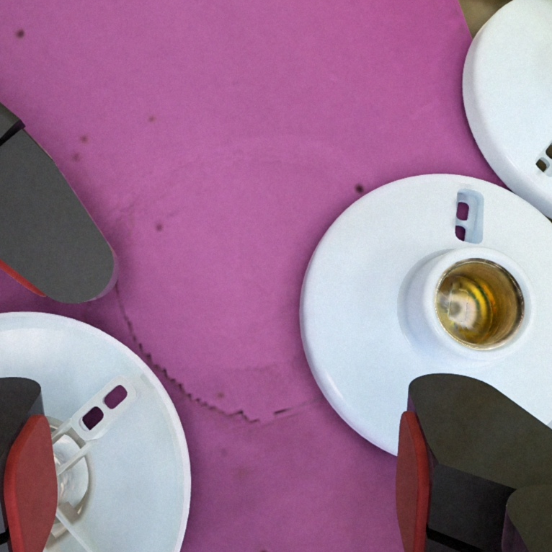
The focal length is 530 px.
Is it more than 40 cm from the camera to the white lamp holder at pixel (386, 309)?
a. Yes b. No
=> b
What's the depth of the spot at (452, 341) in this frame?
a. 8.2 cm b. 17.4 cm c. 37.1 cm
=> b
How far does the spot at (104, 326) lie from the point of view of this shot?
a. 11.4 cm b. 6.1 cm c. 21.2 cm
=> c
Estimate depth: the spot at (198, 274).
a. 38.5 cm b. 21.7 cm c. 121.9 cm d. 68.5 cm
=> b
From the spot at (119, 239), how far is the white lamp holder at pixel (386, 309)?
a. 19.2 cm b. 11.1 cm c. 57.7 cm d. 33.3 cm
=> b
